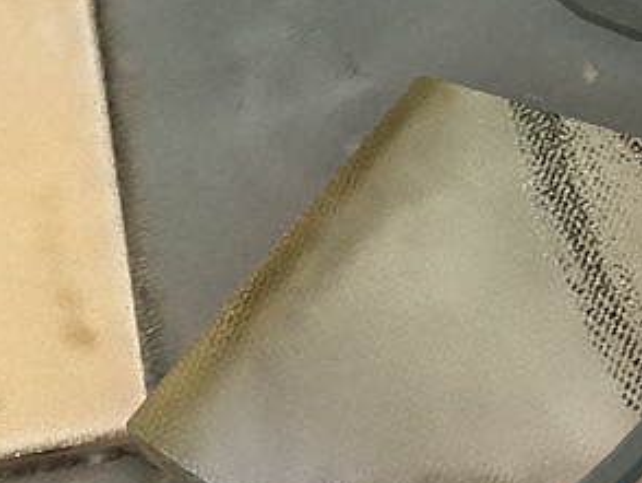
Operator: Pixel x=55, y=204 is how far from the camera?
Robot: About 669 mm from the camera.
Operator: Estimate the camera's range to pixel x=38, y=171.
Robot: 672 mm, roughly.
Operator: Estimate the distance from the camera to pixel x=479, y=311.
Robot: 644 mm from the camera.
Operator: What's the z-distance of pixel x=313, y=429 from the camera?
Robot: Approximately 638 mm.
Operator: What's the camera depth reading for pixel x=55, y=5?
Robot: About 687 mm.
Operator: Please report the distance between the lens and pixel x=188, y=396.
Robot: Approximately 642 mm.
Operator: How far from the camera would you say pixel x=503, y=335 is?
Robot: Pixel x=503, y=335 sits about 642 mm away.
